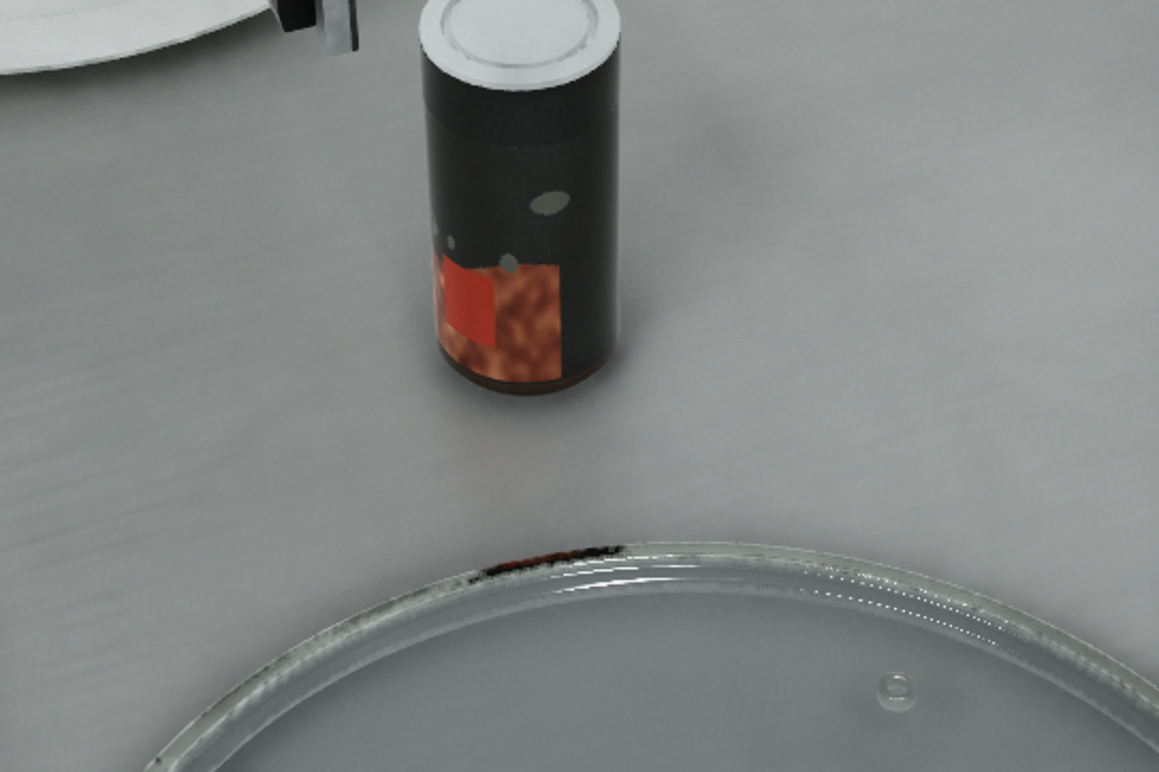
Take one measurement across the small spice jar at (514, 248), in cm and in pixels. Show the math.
Physical size ~ 4.0 cm
Edges: (431, 248), (618, 248)
Apparent size = 618 - 431 = 187 px
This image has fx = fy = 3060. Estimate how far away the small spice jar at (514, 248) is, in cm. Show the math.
Depth = focal length * physical size / apparent size = 3060 * 4.0 / 187 = 65.5 cm
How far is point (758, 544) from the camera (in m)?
0.622
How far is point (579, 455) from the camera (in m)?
0.657
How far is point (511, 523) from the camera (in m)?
0.643
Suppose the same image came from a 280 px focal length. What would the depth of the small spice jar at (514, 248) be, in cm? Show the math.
Depth = focal length * physical size / apparent size = 280 * 4.0 / 187 = 6.0 cm
